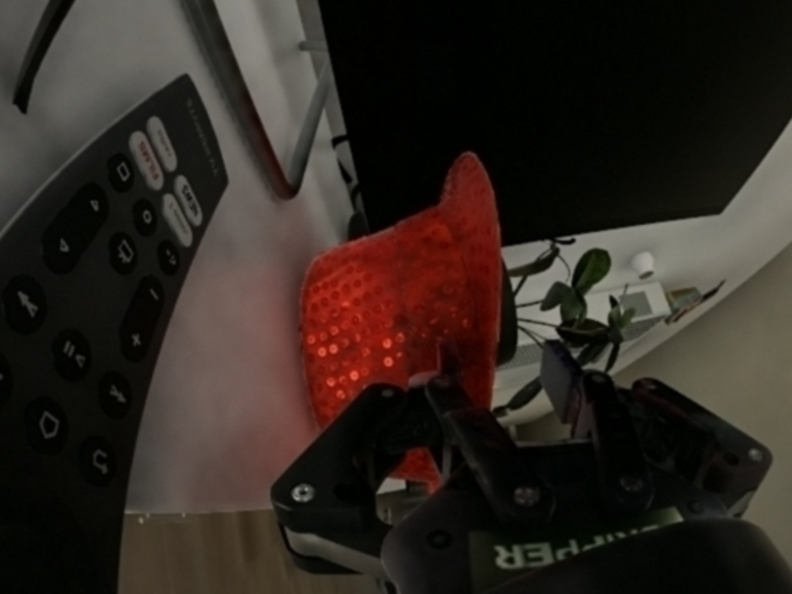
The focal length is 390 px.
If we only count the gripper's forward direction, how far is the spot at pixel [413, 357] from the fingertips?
1.4 cm
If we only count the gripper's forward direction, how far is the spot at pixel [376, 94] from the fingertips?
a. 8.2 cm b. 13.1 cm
b
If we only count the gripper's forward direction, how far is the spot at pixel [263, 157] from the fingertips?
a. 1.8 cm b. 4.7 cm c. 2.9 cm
c
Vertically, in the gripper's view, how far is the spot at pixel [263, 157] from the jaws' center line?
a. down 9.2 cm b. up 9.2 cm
b
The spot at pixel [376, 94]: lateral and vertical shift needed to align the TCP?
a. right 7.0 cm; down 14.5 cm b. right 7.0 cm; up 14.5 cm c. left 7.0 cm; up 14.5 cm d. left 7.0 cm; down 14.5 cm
c
